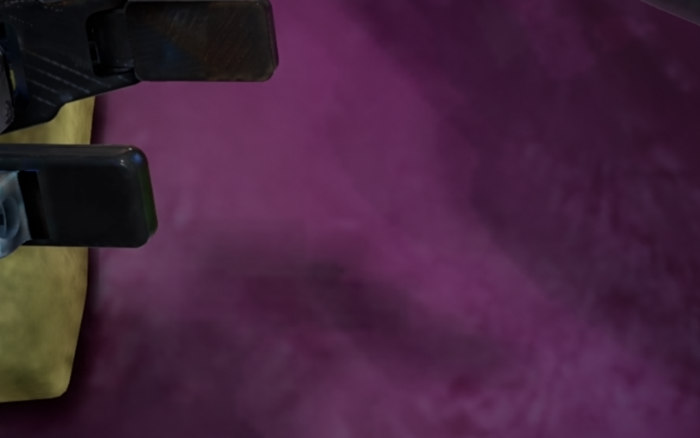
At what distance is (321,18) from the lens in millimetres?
750

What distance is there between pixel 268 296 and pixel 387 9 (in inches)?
5.09

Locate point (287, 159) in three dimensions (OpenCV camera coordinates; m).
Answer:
(-0.024, -0.023, 0.731)

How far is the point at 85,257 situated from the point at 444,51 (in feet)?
0.543

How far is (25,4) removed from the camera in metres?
0.465

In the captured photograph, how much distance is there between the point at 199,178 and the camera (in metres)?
0.729

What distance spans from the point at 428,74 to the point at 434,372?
0.122 meters

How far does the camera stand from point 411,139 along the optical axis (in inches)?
28.90

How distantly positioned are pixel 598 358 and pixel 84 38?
0.987ft

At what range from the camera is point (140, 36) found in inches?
18.71

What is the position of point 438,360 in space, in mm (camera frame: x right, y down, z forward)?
(34, 54, 707)

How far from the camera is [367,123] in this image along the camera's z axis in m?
0.736

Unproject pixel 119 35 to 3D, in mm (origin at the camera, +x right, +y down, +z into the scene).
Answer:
(-59, -47, 479)

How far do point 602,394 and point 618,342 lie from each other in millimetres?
21

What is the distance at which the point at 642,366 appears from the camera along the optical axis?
0.707m

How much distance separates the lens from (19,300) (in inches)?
26.64

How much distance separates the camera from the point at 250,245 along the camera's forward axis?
720mm

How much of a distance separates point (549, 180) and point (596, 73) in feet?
0.165
